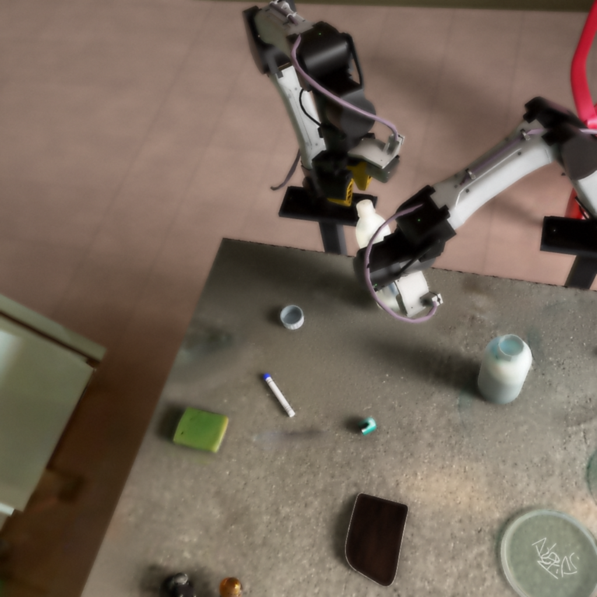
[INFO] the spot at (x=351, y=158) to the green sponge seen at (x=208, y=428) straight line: 0.547 meters.
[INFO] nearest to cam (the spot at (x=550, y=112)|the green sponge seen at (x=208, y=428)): The spot at (x=550, y=112).
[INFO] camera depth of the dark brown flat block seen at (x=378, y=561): 0.986 meters.
